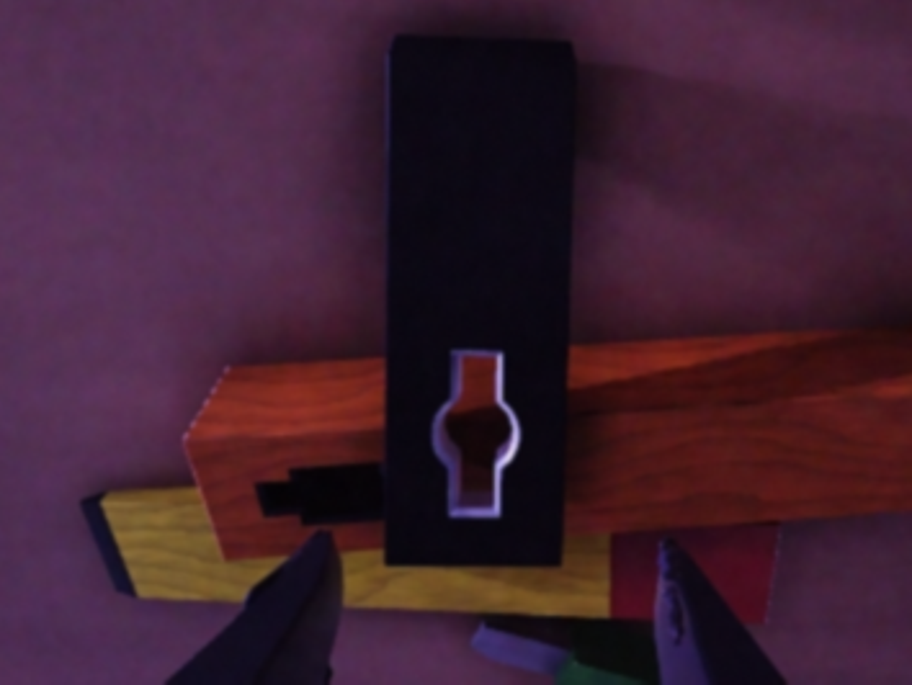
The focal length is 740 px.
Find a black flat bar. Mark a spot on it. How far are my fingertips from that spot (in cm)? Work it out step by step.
Where the fingertips would meet: pixel (499, 572), depth ≈ 10.2 cm
Black flat bar: pixel (454, 178), depth ≈ 10.3 cm
Ahead = object depth - fingertip depth = 10.3 - 10.2 = 0.1 cm
Right of the fingertips ≈ -0.6 cm
Down from the fingertips ≈ -5.4 cm
Distance = sqrt(ahead^2 + right^2 + down^2) = sqrt(0.1^2 + (-0.6)^2 + (-5.4)^2) = 5.4 cm
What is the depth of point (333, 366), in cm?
12.9
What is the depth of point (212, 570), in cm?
14.5
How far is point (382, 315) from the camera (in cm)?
12.8
